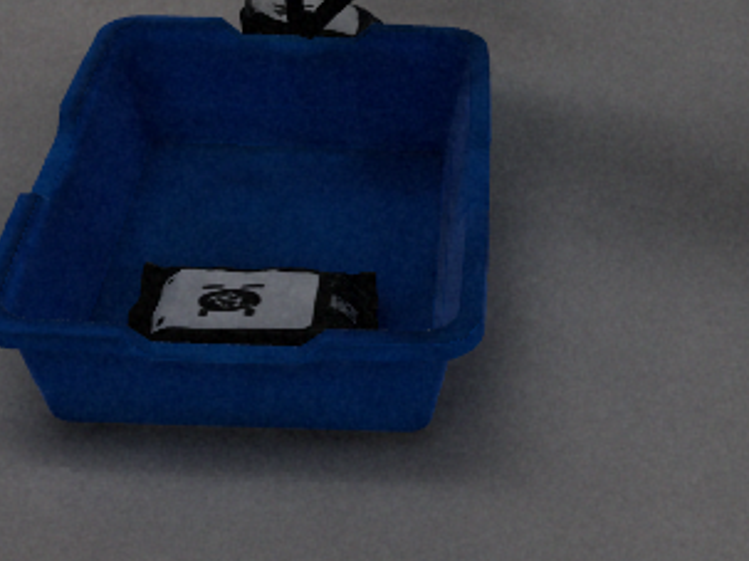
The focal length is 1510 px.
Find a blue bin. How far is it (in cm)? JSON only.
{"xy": [194, 112], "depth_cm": 95.2}
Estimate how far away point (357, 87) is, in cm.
94.6
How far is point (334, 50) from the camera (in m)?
0.936
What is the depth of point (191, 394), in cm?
72.9
